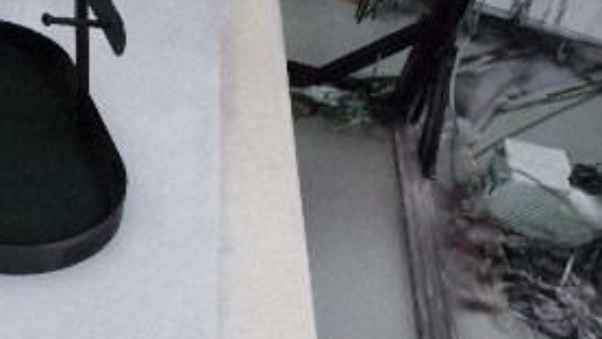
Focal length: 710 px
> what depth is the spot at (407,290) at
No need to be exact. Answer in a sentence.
The camera is 1.5 m from the spot at (407,290).
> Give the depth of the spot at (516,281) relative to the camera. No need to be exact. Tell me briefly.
About 1.6 m from the camera.
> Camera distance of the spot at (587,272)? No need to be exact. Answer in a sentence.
I'd say 1.7 m.
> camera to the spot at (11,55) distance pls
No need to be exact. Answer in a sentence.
The spot at (11,55) sits about 0.7 m away.
